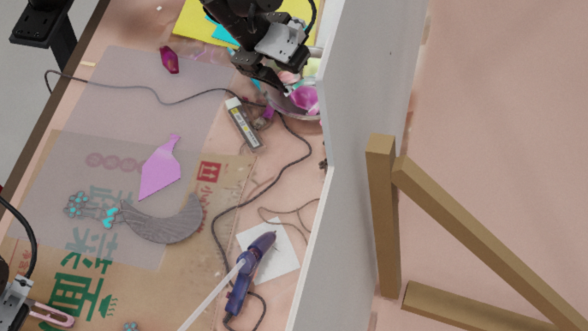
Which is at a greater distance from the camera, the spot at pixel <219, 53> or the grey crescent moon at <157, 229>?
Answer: spot at pixel <219, 53>
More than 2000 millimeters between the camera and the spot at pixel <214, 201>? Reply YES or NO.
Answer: NO
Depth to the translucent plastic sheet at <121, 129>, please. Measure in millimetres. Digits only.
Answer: 1089
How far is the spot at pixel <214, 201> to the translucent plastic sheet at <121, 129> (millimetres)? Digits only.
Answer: 223
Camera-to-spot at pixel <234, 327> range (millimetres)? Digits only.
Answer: 906
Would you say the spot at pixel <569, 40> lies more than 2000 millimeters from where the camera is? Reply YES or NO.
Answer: NO
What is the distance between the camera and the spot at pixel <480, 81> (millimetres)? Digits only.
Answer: 1175
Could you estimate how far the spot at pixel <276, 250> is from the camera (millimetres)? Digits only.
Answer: 975
